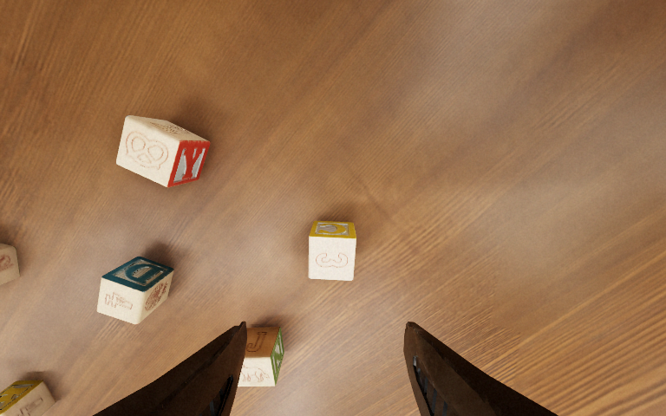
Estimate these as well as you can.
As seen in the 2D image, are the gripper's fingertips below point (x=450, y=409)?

No.

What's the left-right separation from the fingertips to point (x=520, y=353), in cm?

Right by 17.1 cm.

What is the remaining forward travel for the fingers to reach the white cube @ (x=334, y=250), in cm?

5.6 cm.

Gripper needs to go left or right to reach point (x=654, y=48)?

Right.

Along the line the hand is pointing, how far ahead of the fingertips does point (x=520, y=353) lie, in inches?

3.3 in.

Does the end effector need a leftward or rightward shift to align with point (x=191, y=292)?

Left.

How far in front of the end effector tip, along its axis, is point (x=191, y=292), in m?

0.092 m.

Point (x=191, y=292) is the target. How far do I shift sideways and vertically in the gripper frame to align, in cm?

Left by 11.4 cm; down by 4.4 cm.

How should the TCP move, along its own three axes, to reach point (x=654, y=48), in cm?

Right by 19.4 cm; up by 13.0 cm; forward by 7.4 cm.

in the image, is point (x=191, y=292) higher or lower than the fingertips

Higher.

